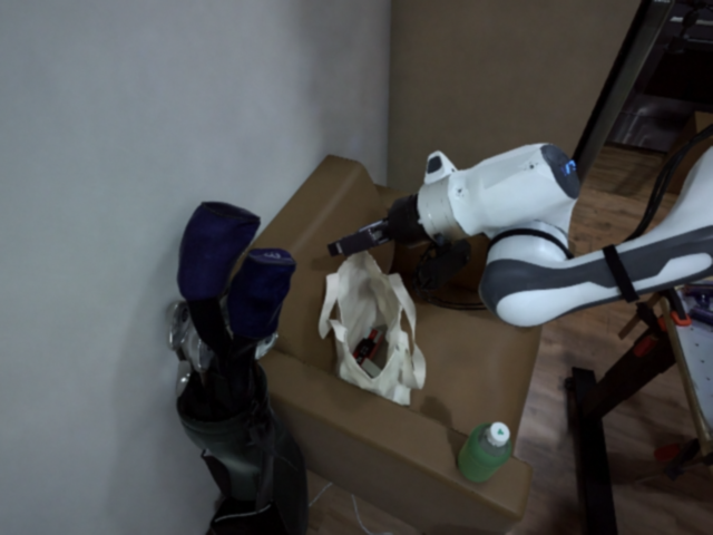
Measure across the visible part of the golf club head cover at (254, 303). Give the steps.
Physical size: about 26.6 cm
Endpoints: (230, 382), (271, 248)
Apparent size = sqrt((271 - 230)^2 + (382 - 248)^2) = 140 px
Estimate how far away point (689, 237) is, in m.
0.381
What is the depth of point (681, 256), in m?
0.389
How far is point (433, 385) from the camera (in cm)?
113.5
